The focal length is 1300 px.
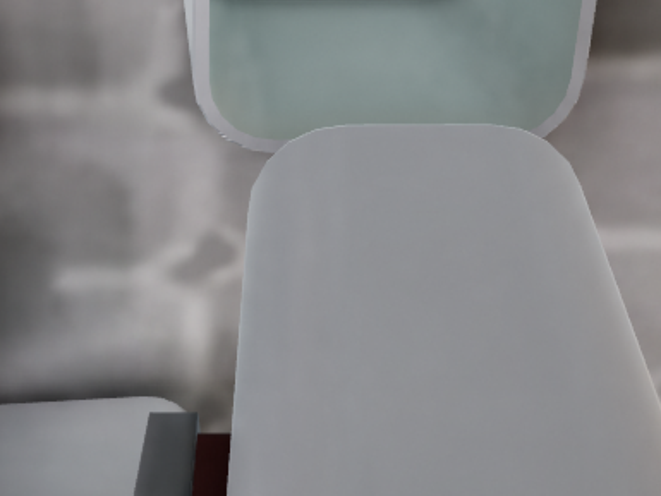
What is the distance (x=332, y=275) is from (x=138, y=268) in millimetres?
117

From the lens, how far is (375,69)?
16.2 cm

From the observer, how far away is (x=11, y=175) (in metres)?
0.196

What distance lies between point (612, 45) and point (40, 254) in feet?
0.307

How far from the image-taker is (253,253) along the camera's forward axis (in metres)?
0.104

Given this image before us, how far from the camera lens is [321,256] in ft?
0.314

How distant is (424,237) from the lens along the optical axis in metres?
0.097

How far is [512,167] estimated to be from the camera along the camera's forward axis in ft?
0.350

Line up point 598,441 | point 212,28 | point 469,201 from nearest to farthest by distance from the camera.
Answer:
point 598,441 < point 469,201 < point 212,28

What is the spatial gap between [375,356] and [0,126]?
0.121 meters

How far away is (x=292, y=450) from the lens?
7.9 centimetres

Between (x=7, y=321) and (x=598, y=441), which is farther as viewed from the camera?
(x=7, y=321)

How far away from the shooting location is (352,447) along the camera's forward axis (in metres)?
0.077

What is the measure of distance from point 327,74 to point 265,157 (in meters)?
0.041

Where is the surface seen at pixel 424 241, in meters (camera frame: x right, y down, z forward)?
(0.007, -0.001, 0.097)

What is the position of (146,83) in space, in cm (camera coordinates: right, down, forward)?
(-2.7, -2.4, 19.1)

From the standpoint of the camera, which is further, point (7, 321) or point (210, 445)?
point (7, 321)

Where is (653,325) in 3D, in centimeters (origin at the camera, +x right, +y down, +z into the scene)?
(5.5, 1.3, 22.5)

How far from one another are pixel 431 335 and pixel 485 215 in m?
0.016

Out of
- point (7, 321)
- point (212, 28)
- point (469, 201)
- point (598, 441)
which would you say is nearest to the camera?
point (598, 441)

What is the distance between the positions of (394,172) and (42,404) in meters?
0.123

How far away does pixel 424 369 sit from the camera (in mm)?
84
